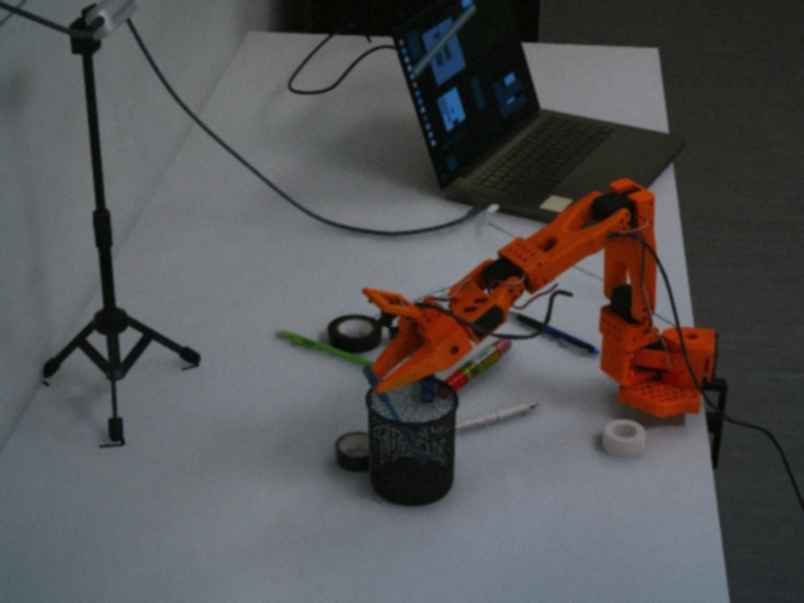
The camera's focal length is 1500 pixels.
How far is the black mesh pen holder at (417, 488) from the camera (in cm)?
148.3
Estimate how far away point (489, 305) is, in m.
1.43
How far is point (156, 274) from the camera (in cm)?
191.2
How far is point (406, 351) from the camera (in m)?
1.46
